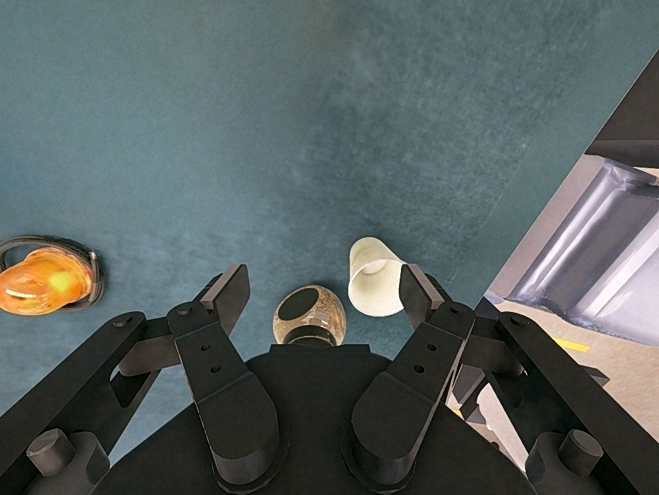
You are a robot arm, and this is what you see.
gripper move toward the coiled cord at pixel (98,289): Left: 30.8 cm; down: 10.5 cm; forward: 15.2 cm
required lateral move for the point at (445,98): Right
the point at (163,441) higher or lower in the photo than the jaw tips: Lower
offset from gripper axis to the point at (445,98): Right: 12.8 cm; up: 12.0 cm
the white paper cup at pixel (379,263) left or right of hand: Right
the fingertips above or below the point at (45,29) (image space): Below
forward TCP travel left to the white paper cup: 17.3 cm
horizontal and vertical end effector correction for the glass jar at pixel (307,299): Left: 2.4 cm; down: 10.7 cm
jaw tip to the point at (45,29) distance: 35.0 cm
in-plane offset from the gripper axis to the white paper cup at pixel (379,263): Right: 7.2 cm; down: 7.7 cm
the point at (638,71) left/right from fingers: Right: 33.5 cm
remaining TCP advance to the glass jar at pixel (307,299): 13.2 cm
